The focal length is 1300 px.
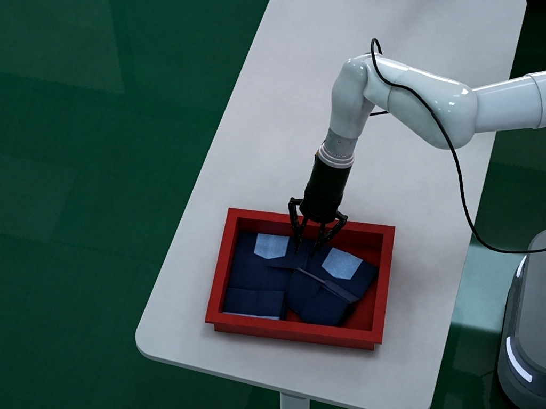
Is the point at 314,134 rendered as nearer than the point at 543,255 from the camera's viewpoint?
Yes

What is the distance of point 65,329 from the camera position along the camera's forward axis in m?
3.445

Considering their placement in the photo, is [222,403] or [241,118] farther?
[222,403]

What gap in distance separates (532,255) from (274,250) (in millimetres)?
880

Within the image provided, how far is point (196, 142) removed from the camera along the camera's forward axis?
381.8cm

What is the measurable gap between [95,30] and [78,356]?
1.178 meters

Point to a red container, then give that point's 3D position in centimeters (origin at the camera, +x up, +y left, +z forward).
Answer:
[362, 332], at (-24.8, -17.3, 250.8)

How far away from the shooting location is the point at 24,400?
3.322 metres

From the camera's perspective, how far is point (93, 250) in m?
3.595

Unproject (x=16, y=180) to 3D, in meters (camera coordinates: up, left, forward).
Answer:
(0.070, 0.742, 3.745)

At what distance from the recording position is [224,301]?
260.2 cm

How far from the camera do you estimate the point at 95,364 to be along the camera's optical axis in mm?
3382

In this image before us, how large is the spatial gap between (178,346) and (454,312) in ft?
3.665

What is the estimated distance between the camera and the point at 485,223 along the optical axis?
3.630 metres

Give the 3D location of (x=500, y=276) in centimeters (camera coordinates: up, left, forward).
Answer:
(-19.5, -62.0, 352.6)

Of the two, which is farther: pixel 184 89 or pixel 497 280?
pixel 184 89

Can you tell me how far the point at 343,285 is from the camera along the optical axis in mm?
2625

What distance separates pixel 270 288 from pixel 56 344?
0.994 metres
